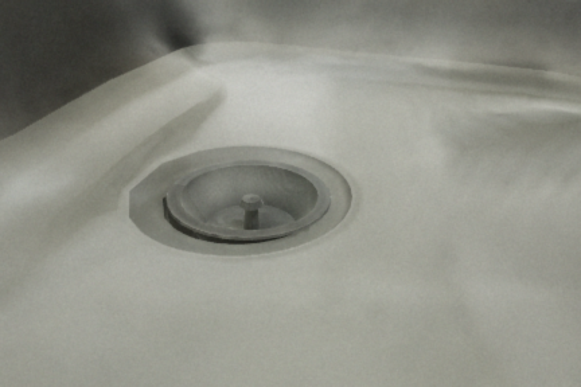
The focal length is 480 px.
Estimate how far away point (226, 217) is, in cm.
22.6
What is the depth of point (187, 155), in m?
0.238
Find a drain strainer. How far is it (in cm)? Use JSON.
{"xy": [192, 200], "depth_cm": 21.7}
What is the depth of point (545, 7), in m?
0.340
